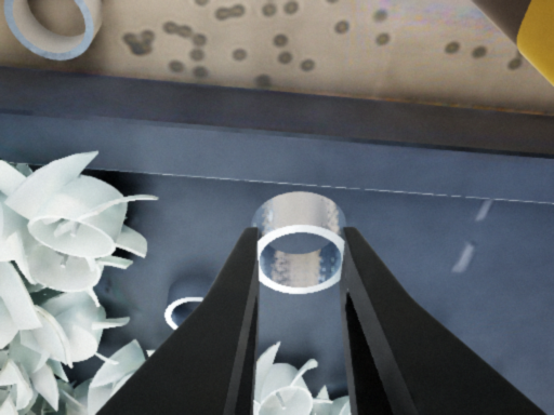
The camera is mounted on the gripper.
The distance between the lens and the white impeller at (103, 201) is 6.2 inches.
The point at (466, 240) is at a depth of 7.8 inches.
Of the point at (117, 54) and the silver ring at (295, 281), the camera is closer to the silver ring at (295, 281).
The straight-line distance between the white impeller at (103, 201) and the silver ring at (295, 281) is 2.5 inches.
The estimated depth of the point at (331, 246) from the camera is 5.3 inches.
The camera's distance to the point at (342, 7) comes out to 6.1 inches.
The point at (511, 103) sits 7.0 inches from the camera.
